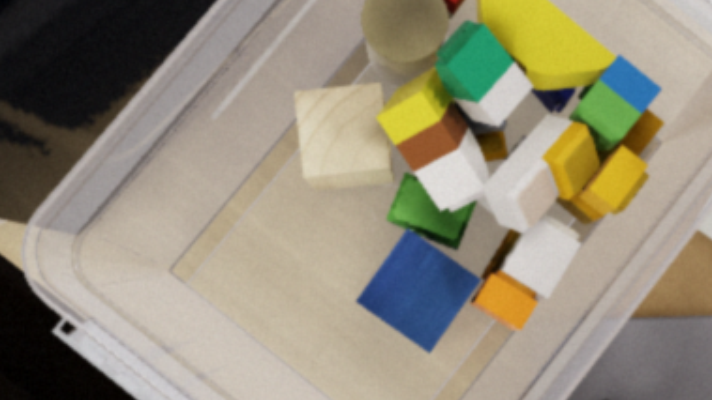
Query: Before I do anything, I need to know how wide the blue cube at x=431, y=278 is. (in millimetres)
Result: About 52 mm.
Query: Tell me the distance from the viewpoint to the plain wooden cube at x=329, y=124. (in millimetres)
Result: About 453 mm.
